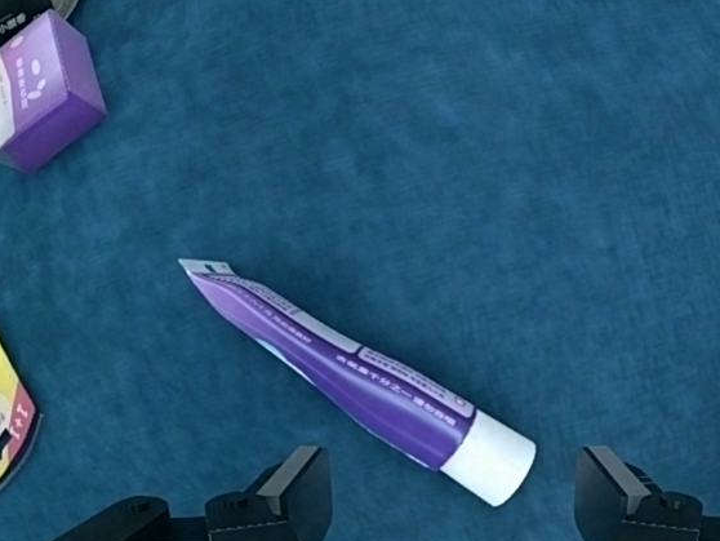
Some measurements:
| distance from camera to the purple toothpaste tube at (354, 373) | 21.7cm. |
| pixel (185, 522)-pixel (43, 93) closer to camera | Pixel (185, 522). |
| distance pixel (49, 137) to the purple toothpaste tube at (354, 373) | 22.2cm. |
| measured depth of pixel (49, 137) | 27.9cm. |
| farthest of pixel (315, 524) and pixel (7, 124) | Pixel (7, 124). |
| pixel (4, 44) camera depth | 27.0cm. |
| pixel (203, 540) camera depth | 8.8cm. |
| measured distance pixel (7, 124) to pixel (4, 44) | 5.9cm. |
